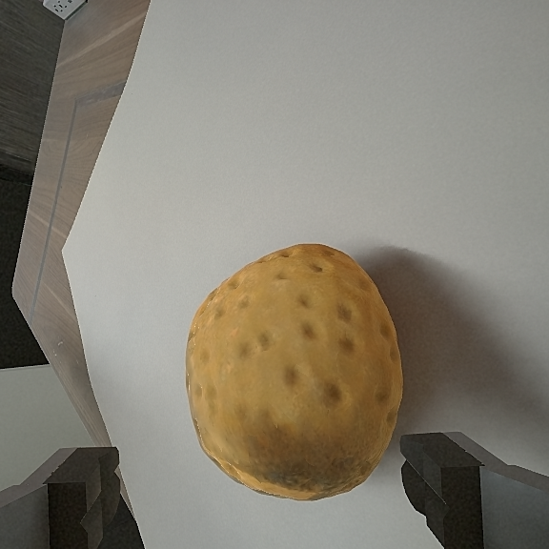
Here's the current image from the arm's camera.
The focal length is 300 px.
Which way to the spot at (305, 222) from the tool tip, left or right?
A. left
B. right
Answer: B.
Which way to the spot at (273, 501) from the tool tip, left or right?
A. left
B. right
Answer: B.
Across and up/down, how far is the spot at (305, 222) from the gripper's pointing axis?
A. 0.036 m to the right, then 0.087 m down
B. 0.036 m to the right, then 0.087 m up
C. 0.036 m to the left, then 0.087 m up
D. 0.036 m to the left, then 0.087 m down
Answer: B.
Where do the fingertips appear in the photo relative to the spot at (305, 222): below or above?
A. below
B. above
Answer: A.
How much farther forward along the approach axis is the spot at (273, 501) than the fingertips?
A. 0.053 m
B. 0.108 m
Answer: B.
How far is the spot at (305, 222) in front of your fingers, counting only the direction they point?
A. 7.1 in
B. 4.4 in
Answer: B.
